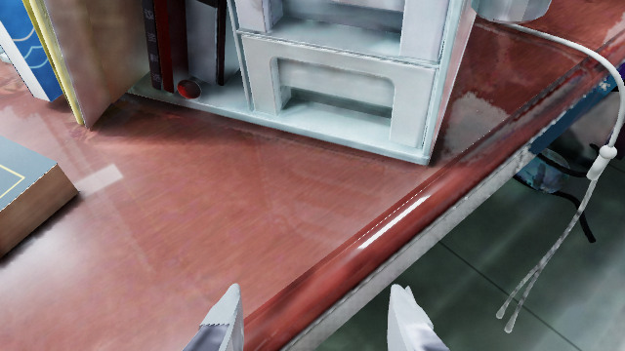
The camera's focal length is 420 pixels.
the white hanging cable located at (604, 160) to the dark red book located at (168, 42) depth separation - 8.2 cm
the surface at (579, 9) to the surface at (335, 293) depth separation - 17.1 cm
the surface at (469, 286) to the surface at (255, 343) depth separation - 84.3 cm
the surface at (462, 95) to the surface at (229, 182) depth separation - 4.8 cm
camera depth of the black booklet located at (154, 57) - 28.3 cm
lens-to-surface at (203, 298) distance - 20.2 cm
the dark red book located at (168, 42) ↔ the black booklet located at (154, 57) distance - 2.1 cm
